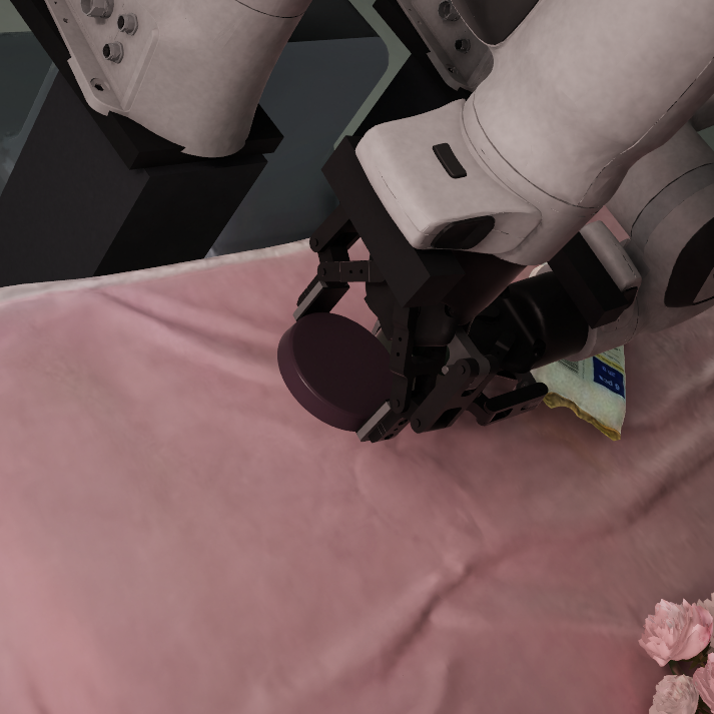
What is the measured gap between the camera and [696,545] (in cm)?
101.1

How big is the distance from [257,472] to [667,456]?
0.470m

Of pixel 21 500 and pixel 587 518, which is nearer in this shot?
pixel 21 500

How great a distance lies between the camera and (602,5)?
1.593 feet

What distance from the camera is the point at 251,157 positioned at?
3.326 feet

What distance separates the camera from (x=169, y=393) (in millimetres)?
784

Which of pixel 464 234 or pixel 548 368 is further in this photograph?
pixel 548 368

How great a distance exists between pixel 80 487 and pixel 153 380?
113mm

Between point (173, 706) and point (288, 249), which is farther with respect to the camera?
point (288, 249)

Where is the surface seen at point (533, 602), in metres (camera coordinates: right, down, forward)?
(0.135, 0.187, 0.852)

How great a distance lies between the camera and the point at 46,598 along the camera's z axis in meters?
0.638

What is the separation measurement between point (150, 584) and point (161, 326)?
21.1 centimetres

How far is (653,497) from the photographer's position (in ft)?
3.341

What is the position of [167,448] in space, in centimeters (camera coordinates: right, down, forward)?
(-12.8, 6.2, 75.4)

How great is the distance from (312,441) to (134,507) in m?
0.166

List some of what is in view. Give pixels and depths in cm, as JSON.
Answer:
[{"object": "pink artificial flower bouquet", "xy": [676, 708], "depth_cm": 82.2}]

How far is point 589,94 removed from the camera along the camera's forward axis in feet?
1.640

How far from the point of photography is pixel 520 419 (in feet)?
3.238
